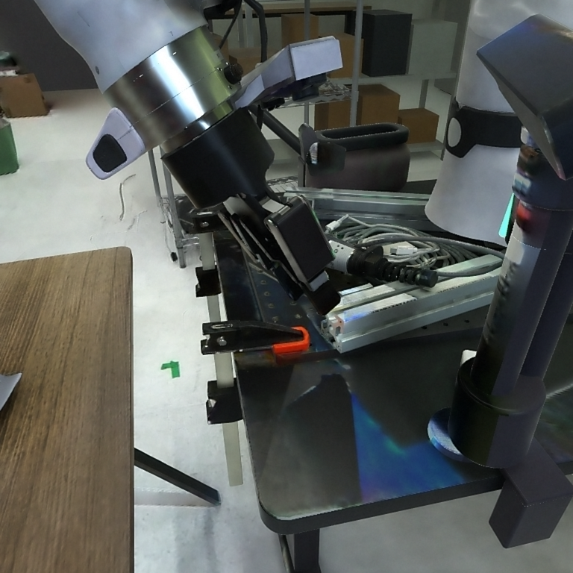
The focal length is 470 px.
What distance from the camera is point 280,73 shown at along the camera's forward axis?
322 mm

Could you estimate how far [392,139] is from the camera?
758 mm

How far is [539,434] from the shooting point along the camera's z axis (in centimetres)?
40.8

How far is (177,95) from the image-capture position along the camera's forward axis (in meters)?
0.303

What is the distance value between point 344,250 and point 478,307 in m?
0.163

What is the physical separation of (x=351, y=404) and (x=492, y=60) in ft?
0.967

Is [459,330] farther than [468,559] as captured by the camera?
No

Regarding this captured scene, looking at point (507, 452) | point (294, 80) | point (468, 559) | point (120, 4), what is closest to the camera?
point (120, 4)

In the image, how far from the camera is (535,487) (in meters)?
0.355

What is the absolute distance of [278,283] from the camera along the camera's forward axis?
57.8 cm

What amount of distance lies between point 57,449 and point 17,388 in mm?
99

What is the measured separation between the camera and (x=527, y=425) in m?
0.327

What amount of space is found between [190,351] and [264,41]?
1244mm

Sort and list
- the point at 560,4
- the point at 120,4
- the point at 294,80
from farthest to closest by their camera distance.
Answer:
1. the point at 560,4
2. the point at 294,80
3. the point at 120,4

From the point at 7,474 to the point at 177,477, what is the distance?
2.267 ft

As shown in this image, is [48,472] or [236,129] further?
[48,472]

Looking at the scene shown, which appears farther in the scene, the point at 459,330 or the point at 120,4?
the point at 459,330

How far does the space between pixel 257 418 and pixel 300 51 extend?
0.963 ft

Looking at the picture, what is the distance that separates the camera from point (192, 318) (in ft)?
5.589

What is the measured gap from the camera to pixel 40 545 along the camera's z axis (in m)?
0.337

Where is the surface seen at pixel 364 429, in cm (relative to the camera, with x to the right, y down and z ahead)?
(6.8, 12.4, 41.0)

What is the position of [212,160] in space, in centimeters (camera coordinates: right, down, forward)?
(-5.1, -8.7, 32.8)

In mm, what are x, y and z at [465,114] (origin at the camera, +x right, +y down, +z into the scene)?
(194, -187, 515)
